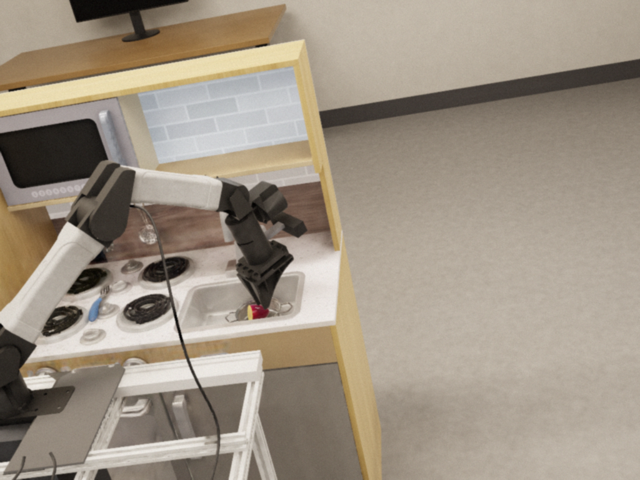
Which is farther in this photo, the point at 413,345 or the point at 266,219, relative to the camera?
the point at 413,345

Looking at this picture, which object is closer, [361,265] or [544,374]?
[544,374]

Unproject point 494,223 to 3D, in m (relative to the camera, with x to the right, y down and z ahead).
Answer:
(0.681, -0.065, 2.972)

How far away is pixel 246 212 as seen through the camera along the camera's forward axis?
1.418 metres

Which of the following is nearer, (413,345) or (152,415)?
(152,415)

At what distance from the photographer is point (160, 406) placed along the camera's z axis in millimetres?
1579

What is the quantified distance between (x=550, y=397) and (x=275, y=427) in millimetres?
849

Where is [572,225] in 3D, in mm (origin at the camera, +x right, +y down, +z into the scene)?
(944, -55, 2844)

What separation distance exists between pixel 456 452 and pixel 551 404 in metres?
0.300

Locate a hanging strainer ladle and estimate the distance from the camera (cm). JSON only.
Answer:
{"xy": [145, 226], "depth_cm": 177.9}

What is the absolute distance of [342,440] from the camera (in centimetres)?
159.1

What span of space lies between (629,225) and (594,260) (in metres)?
0.271

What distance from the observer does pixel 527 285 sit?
2542mm

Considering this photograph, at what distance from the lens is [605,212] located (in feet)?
9.448

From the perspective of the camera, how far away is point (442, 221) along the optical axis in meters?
3.067

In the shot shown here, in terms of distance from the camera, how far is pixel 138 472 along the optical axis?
1694mm

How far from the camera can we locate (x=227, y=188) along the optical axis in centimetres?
138.8

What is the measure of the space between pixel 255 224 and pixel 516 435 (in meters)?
0.959
